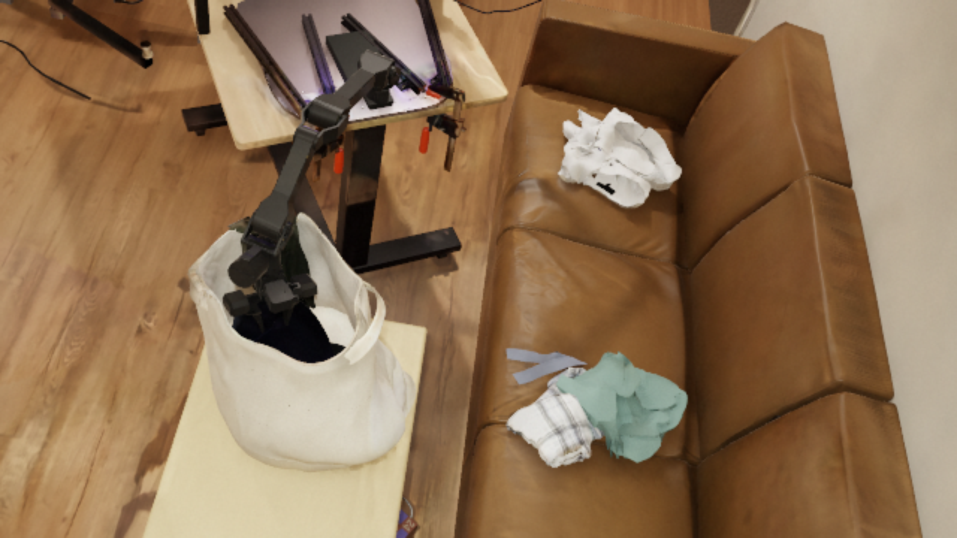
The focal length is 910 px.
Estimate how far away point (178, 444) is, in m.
1.934
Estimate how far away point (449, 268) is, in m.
2.891
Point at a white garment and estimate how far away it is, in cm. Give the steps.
Location: (604, 142)
Opposite edges: (563, 132), (672, 182)
Span in the image = √((672 − 563)² + (182 − 132)²) = 120 px
True span ≈ 34.1 cm
Distance from the camera = focal length × true span / span in the image = 910 × 34.1 / 120 = 258.6 cm
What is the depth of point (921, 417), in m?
1.765
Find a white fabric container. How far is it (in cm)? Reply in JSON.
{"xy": [313, 417], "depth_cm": 171.7}
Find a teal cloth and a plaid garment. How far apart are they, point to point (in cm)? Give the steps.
Teal cloth: at (627, 396), depth ≈ 205.6 cm
Plaid garment: at (562, 446), depth ≈ 198.9 cm
Difference across the image ≈ 18.1 cm
Depth difference = 205.6 − 198.9 = 6.7 cm
Total distance = √(difference across the image² + depth difference²) = √(18.1² + 6.7²) = 19.3 cm
